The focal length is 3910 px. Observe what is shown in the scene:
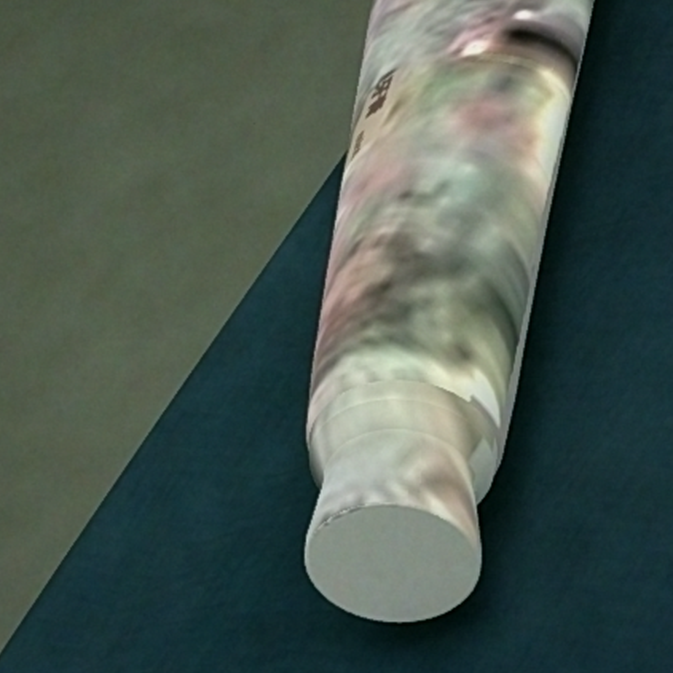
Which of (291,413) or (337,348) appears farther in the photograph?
(291,413)

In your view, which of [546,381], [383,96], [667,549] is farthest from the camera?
[383,96]

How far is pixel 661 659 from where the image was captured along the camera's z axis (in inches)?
21.80

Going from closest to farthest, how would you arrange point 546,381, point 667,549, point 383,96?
1. point 667,549
2. point 546,381
3. point 383,96

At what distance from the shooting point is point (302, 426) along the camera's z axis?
63.8cm

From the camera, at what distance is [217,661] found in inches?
23.99

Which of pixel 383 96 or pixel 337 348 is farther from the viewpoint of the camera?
pixel 383 96

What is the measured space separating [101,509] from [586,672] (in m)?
0.12

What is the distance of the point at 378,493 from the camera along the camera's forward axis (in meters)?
0.57

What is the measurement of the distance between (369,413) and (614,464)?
39 millimetres

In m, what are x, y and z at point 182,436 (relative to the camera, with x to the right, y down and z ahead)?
(-0.026, 0.017, 0.655)

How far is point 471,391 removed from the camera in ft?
1.92

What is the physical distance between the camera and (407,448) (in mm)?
576

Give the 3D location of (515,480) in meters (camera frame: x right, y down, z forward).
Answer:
(0.027, 0.022, 0.598)

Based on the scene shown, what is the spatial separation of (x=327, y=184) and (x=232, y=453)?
0.202 feet

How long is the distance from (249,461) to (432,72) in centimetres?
7.3

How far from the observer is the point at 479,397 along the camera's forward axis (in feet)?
1.92

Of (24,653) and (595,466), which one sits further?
(24,653)

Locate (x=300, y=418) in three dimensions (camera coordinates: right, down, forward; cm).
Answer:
(-0.6, 1.3, 64.0)

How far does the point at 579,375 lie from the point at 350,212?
0.166ft

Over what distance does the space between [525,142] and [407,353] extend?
0.06 m

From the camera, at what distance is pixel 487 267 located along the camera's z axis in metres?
0.60

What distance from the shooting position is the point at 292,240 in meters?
0.68
